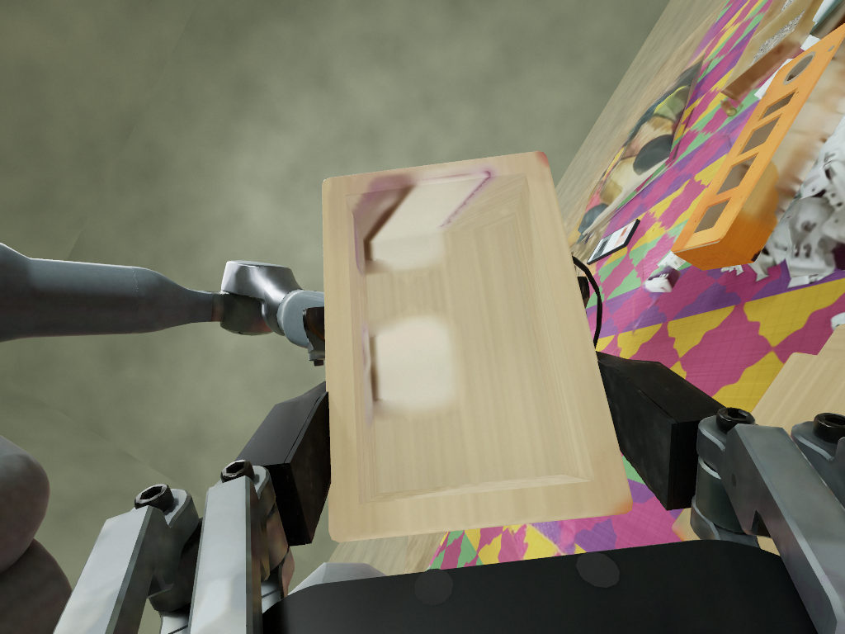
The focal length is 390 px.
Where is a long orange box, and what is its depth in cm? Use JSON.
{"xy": [778, 91], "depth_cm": 41.8}
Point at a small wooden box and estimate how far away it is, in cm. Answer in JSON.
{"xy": [472, 372], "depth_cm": 13.9}
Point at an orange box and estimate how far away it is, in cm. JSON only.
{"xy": [796, 154], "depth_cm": 37.0}
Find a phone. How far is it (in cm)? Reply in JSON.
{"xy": [613, 245], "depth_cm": 88.2}
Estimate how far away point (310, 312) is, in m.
0.147
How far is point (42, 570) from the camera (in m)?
0.229
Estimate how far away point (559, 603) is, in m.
0.043
